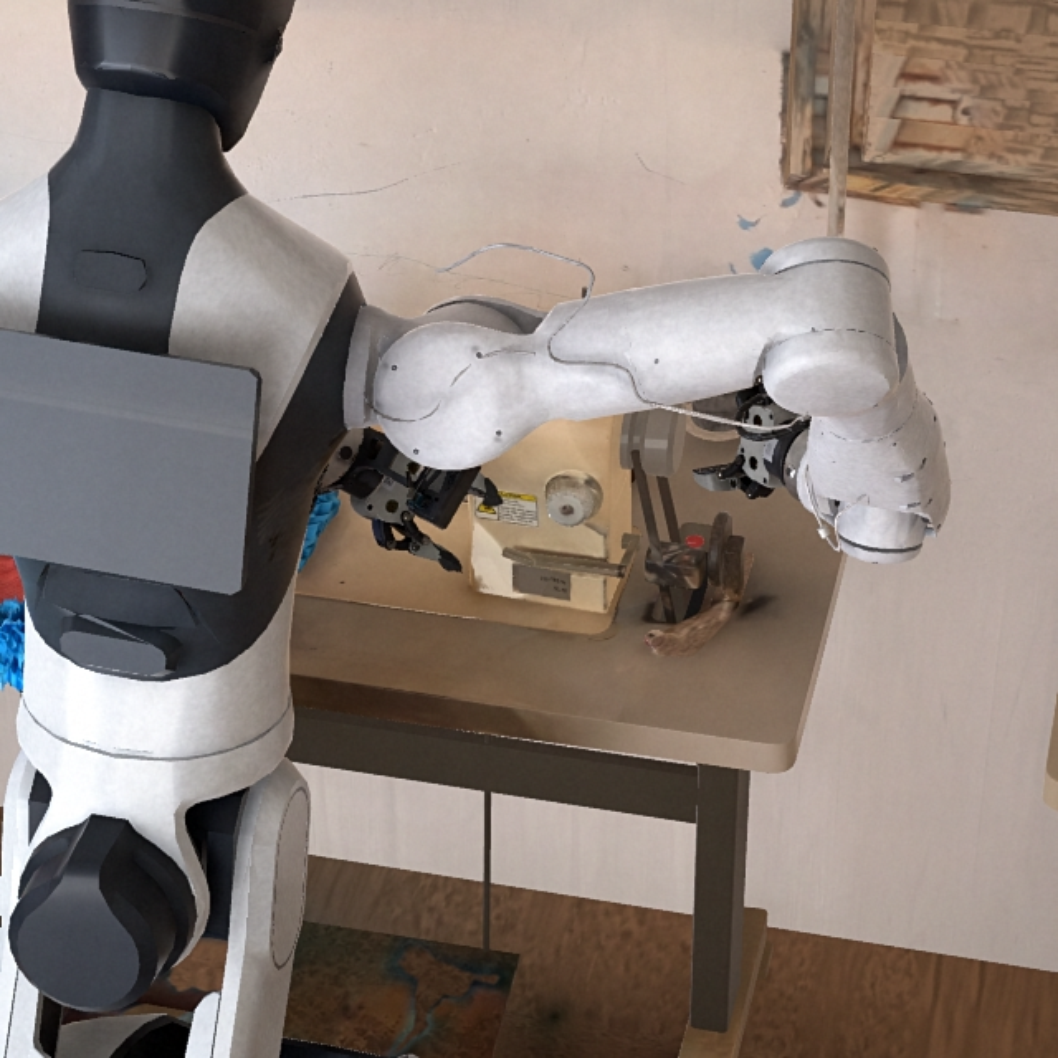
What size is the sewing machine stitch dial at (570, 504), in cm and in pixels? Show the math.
Real span ≈ 4.4 cm
Endpoints: (547, 492), (590, 514)
Apparent span = √((590 − 547)² + (514 − 492)²) = 48 px
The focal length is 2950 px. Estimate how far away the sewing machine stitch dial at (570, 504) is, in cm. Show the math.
Depth = focal length × real span / apparent span = 2950 × 4.4 / 48 = 270.4 cm
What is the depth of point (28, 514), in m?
2.193
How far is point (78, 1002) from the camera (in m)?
2.375
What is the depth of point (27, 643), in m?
2.422
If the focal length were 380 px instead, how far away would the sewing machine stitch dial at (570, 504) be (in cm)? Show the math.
Depth = focal length × real span / apparent span = 380 × 4.4 / 48 = 34.8 cm
